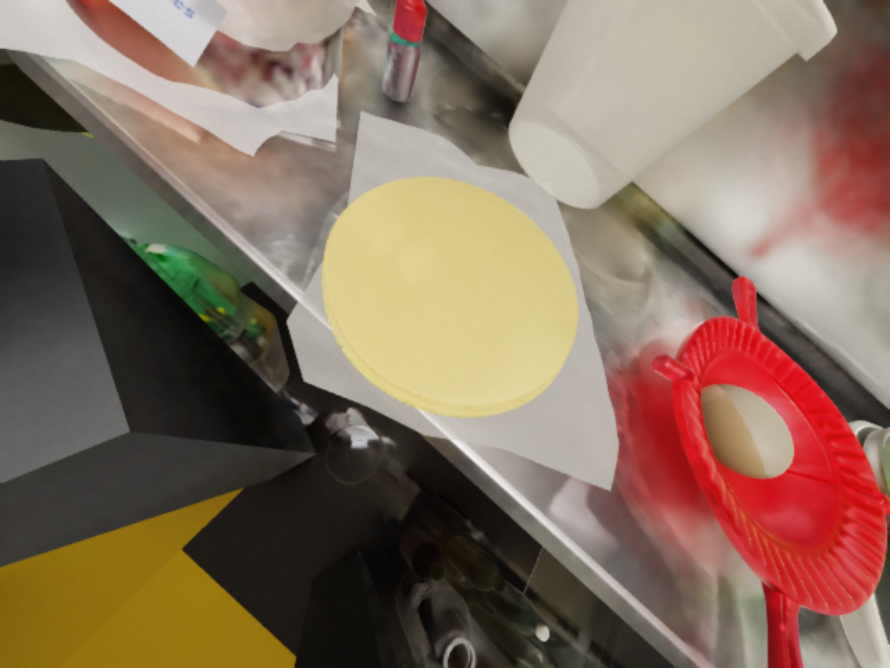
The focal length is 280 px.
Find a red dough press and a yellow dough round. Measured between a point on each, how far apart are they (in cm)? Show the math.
Red dough press: pixel (805, 530), depth: about 16.9 cm
Yellow dough round: pixel (409, 311), depth: about 14.6 cm
Offset across the image: about 26.7 cm
Depth offset = 16.9 - 14.6 = 2.3 cm
Distance = sqrt(offset across the image^2 + depth offset^2) = sqrt(26.7^2 + 2.3^2) = 26.8 cm
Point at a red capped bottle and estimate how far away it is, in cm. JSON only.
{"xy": [409, 60], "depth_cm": 20.6}
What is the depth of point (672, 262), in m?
0.278
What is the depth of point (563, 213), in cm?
25.0
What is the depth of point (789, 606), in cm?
13.7
